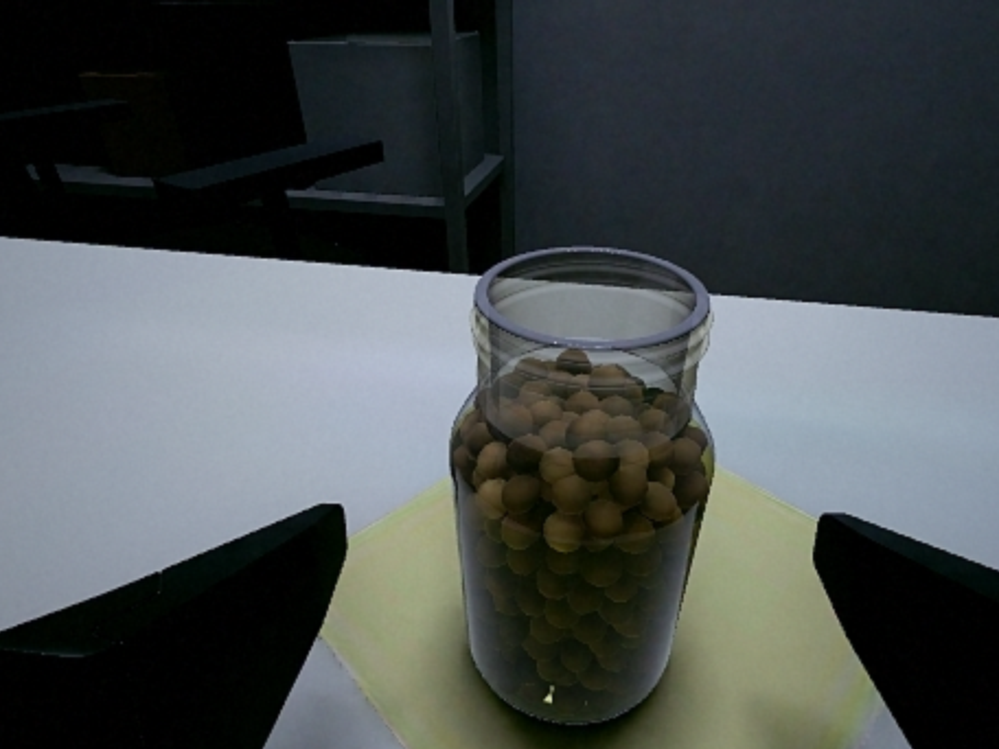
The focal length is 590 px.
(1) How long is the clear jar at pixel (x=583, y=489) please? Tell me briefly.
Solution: Along its longest axis, the clear jar at pixel (x=583, y=489) measures 9.1 cm.
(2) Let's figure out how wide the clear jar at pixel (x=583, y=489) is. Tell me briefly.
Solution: Width-wise, the clear jar at pixel (x=583, y=489) comes in at 4.2 cm.
